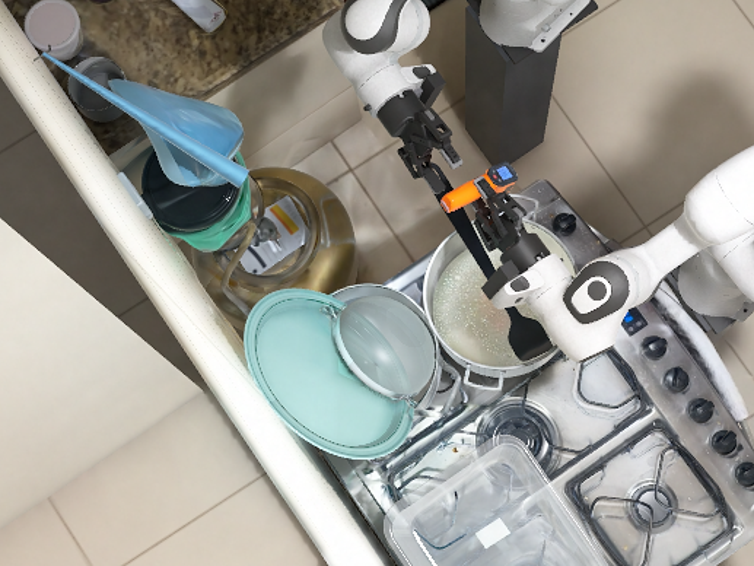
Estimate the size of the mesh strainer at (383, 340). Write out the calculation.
Real size: about 18.9 cm
Opposite edges: (368, 296), (404, 396)
Size in pixels = sqrt((404 - 368)^2 + (396 - 296)^2) = 106 px
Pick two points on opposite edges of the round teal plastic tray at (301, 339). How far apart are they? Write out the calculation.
Real size: about 34.1 cm
Opposite edges: (267, 294), (376, 457)
Size in pixels = sqrt((376 - 267)^2 + (457 - 294)^2) = 196 px
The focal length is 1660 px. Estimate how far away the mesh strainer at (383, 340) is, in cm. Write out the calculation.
Distance = focal length * real size / size in pixels = 1660 * 18.9 / 106 = 296.0 cm
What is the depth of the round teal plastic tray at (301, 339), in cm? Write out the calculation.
Distance = focal length * real size / size in pixels = 1660 * 34.1 / 196 = 288.8 cm
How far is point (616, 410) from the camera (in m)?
3.092
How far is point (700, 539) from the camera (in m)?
3.038
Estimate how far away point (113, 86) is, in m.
3.028
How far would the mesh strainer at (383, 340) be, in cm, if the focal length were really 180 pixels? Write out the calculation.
Distance = focal length * real size / size in pixels = 180 * 18.9 / 106 = 32.1 cm
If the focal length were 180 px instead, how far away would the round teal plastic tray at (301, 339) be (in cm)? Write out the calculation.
Distance = focal length * real size / size in pixels = 180 * 34.1 / 196 = 31.3 cm
